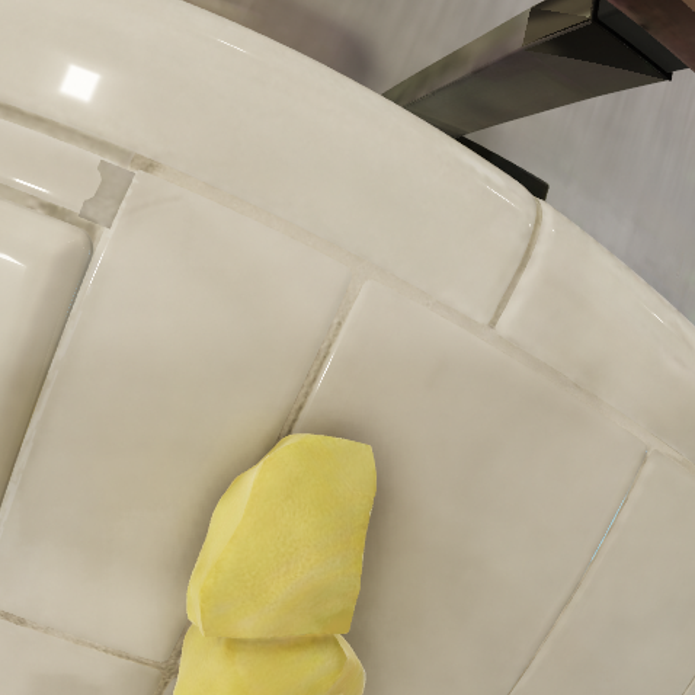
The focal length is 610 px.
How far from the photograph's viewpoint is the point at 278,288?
134 mm

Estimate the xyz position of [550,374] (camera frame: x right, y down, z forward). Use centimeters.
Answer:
(5.5, 0.6, 16.1)

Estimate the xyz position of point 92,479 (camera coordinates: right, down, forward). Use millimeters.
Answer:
(-56, 29, 126)

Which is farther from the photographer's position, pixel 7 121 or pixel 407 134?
pixel 407 134

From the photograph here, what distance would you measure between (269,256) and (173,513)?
0.06 metres

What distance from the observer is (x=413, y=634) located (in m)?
0.16

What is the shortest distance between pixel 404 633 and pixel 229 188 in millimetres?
125

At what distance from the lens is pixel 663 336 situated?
17.0 cm

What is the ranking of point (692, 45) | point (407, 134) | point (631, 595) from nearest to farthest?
point (407, 134) < point (631, 595) < point (692, 45)

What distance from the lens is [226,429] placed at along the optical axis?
13.4 centimetres

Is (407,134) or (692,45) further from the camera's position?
(692,45)

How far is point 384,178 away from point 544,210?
0.05 m

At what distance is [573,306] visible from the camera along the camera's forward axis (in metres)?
0.16

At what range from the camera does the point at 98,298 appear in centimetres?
12.1

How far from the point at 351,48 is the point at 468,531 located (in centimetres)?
106.8

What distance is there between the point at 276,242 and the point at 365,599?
0.09 m

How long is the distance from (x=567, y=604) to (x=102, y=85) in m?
0.19

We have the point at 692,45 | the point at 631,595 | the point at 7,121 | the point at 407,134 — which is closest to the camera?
the point at 7,121

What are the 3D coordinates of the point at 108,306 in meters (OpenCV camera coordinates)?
(-0.050, -0.010, 0.122)

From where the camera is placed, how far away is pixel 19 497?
120mm

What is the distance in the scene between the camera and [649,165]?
4.268 feet

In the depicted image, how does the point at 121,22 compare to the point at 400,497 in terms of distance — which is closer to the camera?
the point at 121,22

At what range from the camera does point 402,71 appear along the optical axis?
1.08m
